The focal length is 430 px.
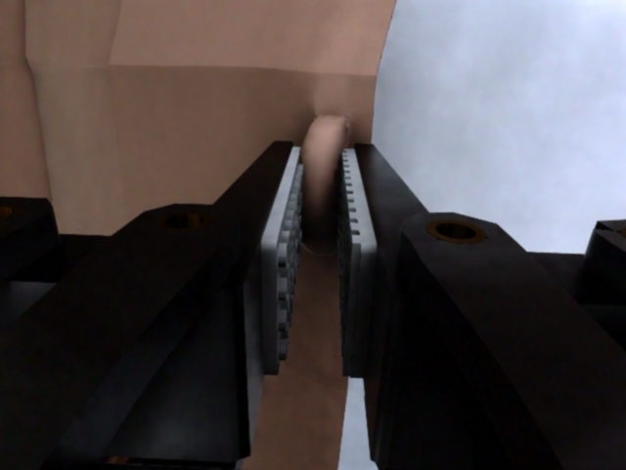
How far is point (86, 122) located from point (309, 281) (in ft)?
0.560

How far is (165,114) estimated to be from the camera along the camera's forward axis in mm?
161

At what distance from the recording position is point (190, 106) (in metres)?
0.147

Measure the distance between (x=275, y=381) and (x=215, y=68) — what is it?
107 millimetres

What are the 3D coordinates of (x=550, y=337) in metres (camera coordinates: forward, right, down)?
(0.029, 0.016, 0.007)

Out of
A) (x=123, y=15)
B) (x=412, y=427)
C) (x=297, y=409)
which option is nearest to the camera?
(x=412, y=427)

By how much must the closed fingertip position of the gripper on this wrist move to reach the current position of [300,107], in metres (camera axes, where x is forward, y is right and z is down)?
(0.002, -0.005, -0.021)

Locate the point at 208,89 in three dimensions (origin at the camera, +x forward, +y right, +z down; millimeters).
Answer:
(137, -33, -46)

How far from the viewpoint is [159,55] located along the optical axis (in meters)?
0.156

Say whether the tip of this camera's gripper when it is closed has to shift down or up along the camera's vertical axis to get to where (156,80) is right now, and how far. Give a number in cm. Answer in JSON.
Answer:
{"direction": "up", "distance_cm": 4.7}

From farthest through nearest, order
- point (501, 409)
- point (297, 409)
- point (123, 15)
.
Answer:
point (123, 15), point (297, 409), point (501, 409)

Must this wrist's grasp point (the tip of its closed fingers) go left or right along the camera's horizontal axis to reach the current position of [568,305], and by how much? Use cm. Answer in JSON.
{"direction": "right", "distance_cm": 1.7}

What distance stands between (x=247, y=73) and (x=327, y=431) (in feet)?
0.379

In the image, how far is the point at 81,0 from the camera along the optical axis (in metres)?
0.215

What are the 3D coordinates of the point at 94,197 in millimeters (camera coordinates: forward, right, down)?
(239, -121, -21)

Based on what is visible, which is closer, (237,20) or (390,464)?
(390,464)

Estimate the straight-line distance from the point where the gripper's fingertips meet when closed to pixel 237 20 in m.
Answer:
0.062

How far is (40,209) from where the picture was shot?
0.047 meters

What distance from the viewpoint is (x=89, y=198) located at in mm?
246

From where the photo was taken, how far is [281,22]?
0.369 ft

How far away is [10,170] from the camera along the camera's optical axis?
30.9 centimetres

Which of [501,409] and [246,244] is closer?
[501,409]

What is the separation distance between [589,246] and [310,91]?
0.073m

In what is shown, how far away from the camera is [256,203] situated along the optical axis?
0.063m

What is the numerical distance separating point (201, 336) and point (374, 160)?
0.057m

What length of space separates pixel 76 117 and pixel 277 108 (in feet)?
0.569

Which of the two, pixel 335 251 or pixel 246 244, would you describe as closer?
pixel 246 244
